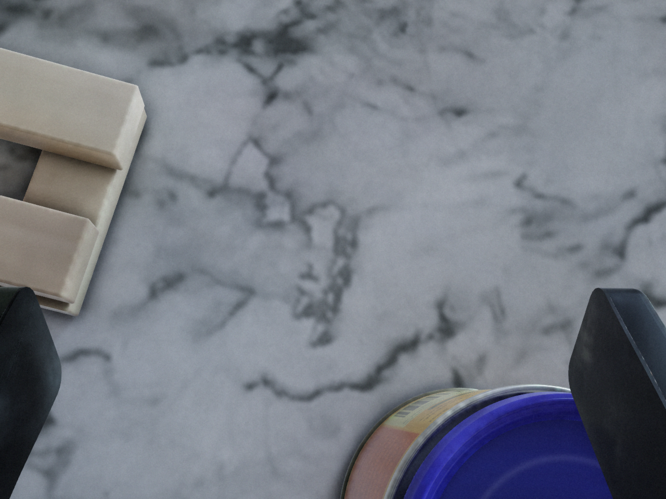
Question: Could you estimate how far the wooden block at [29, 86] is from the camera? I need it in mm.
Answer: 200

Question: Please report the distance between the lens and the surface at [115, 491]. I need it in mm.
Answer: 205

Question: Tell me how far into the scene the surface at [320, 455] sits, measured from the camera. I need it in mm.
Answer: 216

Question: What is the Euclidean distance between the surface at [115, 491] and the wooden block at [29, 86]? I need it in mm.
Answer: 130

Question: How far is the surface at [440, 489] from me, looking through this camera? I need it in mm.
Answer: 152

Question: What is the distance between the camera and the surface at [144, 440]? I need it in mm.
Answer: 210

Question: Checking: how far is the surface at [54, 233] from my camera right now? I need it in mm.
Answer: 191

